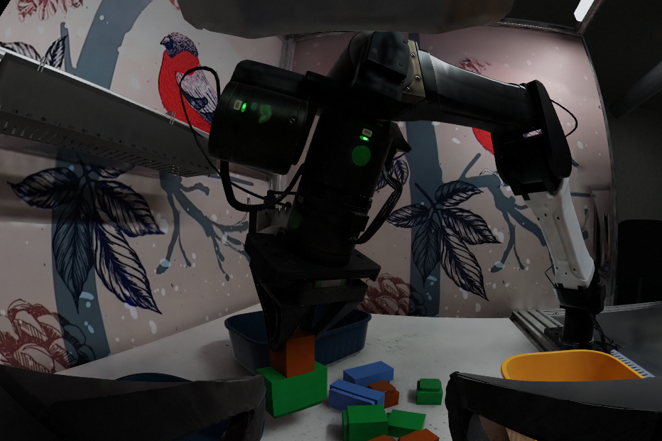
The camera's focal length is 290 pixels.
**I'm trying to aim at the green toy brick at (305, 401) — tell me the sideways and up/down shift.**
50 millimeters to the left; 109 millimeters down

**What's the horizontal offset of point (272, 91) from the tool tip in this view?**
56 millimeters to the left

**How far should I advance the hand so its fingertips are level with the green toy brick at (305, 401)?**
about 161 millimeters

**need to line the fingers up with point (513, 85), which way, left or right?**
right

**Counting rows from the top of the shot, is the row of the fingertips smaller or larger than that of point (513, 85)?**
larger

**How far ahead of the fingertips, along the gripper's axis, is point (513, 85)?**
about 187 millimeters

